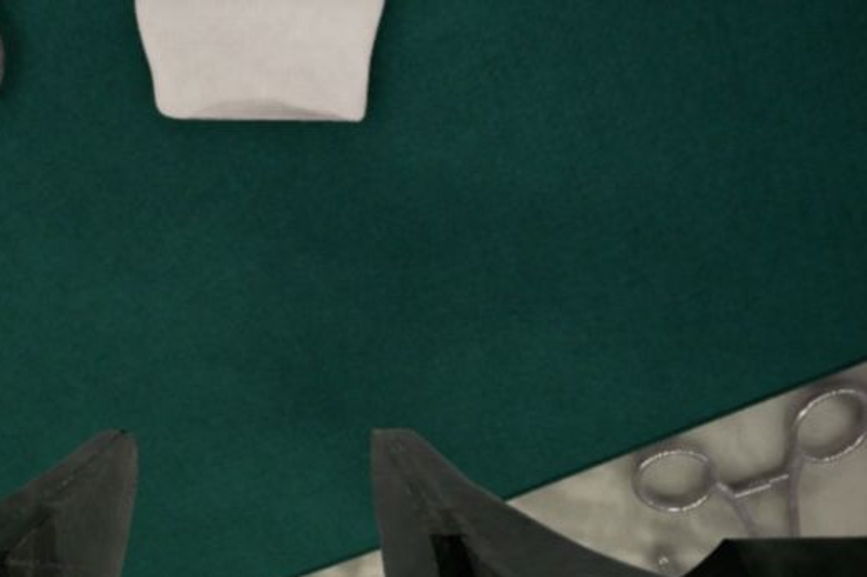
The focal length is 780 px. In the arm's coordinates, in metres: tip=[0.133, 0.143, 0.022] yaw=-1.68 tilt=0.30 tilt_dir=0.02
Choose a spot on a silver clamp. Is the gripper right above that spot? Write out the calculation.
Silver clamp: at (797, 464)
Spot straight below the gripper: (272, 274)
Error right in the picture ≈ 0.150 m
Error up in the picture ≈ -0.056 m
Picture right, in the arm's axes = (cos(yaw), sin(yaw)) = (cos(-1.68), sin(-1.68)) = (-0.109, -0.994)
Picture up, in the arm's axes = (-sin(yaw), cos(yaw)) = (0.994, -0.109)
Move = error right * picture right + error up * picture up = 0.150 * (-0.109, -0.994) + (-0.056) * (0.994, -0.109) = (-0.072, -0.143) m
Goal = tip + move = (0.133, 0.143) + (-0.072, -0.143) = (0.061, 0.000) m
Length of the move = sqrt((-0.072)^2 + (-0.143)^2) = 0.160 m
Lined up (within 0.02 m)? 0.160 >= 0.02, so no
